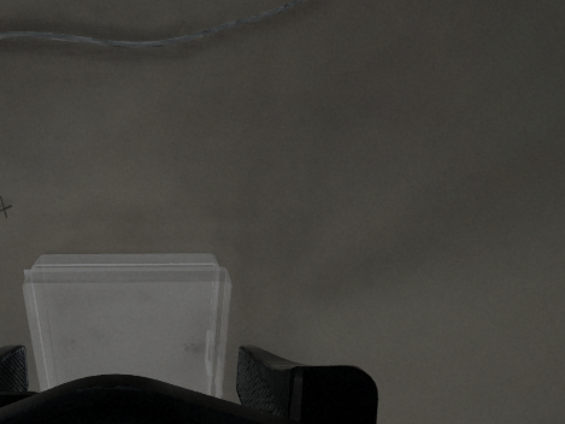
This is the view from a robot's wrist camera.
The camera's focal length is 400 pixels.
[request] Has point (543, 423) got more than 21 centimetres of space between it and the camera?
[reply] yep
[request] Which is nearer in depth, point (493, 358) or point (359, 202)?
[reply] point (359, 202)
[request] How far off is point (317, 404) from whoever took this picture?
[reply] around 11.4 centimetres
